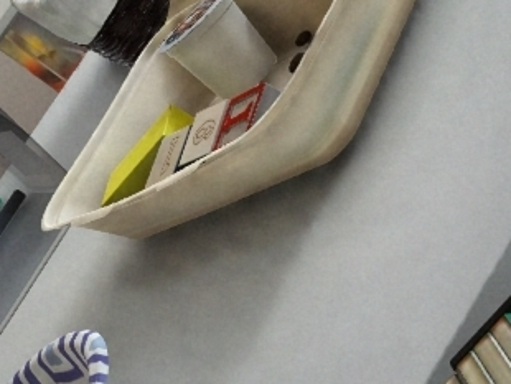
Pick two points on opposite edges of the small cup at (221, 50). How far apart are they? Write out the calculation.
Actual size ≈ 3.9 cm
Endpoints: (196, 76), (250, 22)
Size in pixels = √((250 − 196)² + (76 − 22)²) = 76 px
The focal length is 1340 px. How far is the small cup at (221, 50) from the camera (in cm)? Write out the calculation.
Depth = focal length × actual size ÷ size in pixels = 1340 × 3.9 ÷ 76 = 68.8 cm
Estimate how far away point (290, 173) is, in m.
0.580
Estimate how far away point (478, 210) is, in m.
0.444
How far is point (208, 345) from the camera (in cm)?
56.1
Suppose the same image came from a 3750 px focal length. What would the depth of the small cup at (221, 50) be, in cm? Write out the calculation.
Depth = focal length × actual size ÷ size in pixels = 3750 × 3.9 ÷ 76 = 192.4 cm
